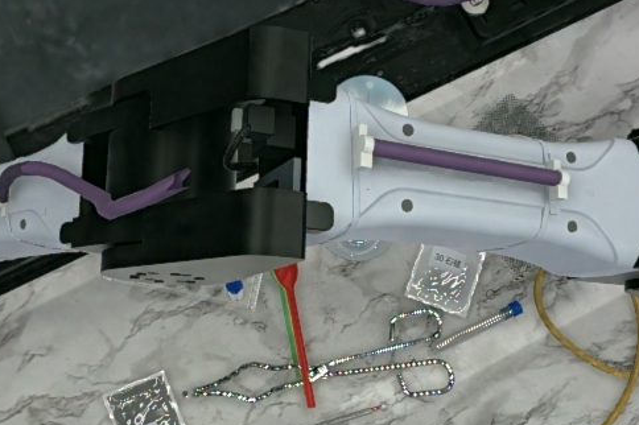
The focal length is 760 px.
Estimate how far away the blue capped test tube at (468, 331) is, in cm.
66.5
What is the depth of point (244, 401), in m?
0.658
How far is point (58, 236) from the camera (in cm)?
37.9
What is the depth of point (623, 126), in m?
0.703
